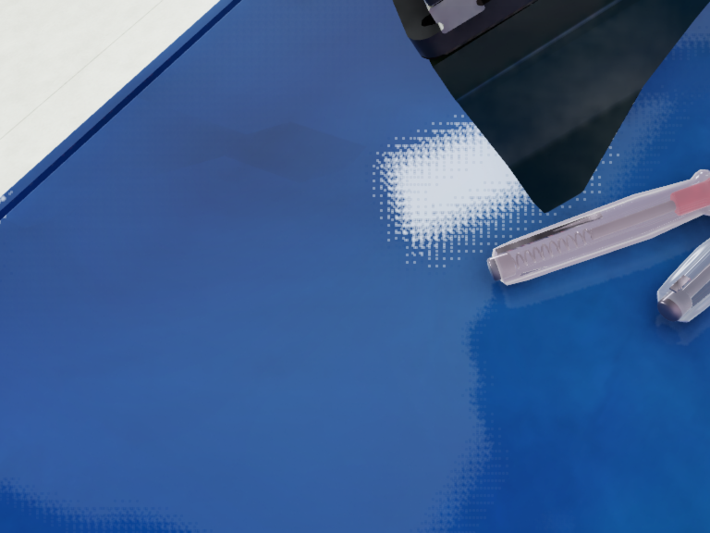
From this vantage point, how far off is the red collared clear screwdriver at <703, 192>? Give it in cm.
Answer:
Estimated at 26.4 centimetres.
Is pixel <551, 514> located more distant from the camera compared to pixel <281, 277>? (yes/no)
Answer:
no
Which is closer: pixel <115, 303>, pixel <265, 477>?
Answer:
Pixel <265, 477> is nearer.
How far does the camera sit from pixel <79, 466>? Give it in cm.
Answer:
Somewhere near 26.8 centimetres.
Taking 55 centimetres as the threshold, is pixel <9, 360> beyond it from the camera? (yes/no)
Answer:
no
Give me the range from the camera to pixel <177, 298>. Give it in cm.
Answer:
Maybe 30.2 centimetres.
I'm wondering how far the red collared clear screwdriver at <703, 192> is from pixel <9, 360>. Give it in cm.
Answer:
Around 21.8 centimetres, point to point.
